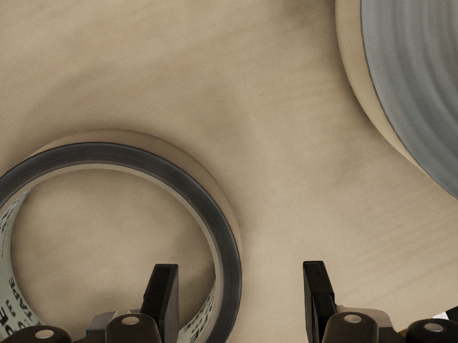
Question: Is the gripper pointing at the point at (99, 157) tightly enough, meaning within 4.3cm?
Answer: no

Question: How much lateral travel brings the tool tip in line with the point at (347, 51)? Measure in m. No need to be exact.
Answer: 0.03m to the right

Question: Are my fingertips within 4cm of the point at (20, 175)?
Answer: no

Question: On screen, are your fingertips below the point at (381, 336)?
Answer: no

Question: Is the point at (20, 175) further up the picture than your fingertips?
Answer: yes

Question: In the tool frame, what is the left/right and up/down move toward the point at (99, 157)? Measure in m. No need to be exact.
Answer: 0.05m to the left, then 0.04m up

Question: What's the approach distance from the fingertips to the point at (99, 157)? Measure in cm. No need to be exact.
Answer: 1cm

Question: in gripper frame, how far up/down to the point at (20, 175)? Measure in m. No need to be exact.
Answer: 0.04m up

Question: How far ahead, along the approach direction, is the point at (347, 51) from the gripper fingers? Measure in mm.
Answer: 19mm

